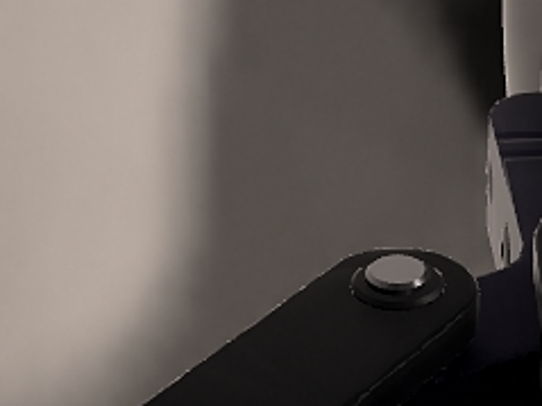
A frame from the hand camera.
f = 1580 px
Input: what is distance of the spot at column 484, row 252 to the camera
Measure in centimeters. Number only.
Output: 22.6
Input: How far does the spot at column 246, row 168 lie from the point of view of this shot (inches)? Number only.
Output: 6.8
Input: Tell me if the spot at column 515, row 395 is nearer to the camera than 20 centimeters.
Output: yep
